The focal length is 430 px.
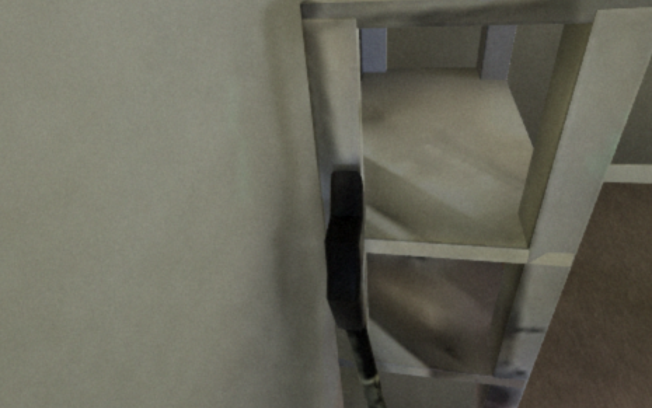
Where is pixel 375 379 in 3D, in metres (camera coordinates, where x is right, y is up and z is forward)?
(0.047, -0.166, 0.415)

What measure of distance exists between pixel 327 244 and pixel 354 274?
31 millimetres

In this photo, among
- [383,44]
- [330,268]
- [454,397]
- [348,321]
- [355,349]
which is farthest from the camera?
[454,397]

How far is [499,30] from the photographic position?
1.924 ft

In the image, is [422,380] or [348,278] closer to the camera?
[348,278]

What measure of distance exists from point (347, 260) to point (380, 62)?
0.45 metres

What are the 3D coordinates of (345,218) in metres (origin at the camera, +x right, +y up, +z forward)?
(0.015, -0.011, 0.332)

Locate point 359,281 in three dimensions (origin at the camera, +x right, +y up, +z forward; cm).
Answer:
(2.5, -5.8, 32.7)

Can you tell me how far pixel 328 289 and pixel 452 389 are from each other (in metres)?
0.50

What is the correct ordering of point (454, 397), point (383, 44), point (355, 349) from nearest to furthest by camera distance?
point (355, 349) < point (383, 44) < point (454, 397)

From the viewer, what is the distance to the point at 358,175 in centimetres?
32.9

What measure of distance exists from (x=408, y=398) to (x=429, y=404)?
3.4 centimetres

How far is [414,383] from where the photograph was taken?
730 mm

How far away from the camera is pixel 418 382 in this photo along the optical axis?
2.401ft

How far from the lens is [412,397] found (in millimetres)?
712

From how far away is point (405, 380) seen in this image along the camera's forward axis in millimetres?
735

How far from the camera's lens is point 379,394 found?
42.6 centimetres

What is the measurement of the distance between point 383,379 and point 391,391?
0.083 ft

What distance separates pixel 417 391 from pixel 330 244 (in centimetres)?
51.3

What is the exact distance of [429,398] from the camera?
70.8cm

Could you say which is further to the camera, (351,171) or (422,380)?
(422,380)

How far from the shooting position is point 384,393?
28.39 inches
